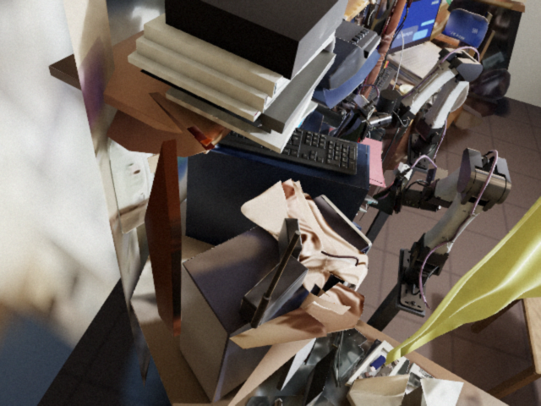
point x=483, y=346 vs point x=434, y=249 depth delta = 1053mm.
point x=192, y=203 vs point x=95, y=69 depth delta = 511mm.
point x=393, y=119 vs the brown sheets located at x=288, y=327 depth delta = 678mm.
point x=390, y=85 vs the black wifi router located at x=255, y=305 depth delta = 1442mm.
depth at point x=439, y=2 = 2311mm.
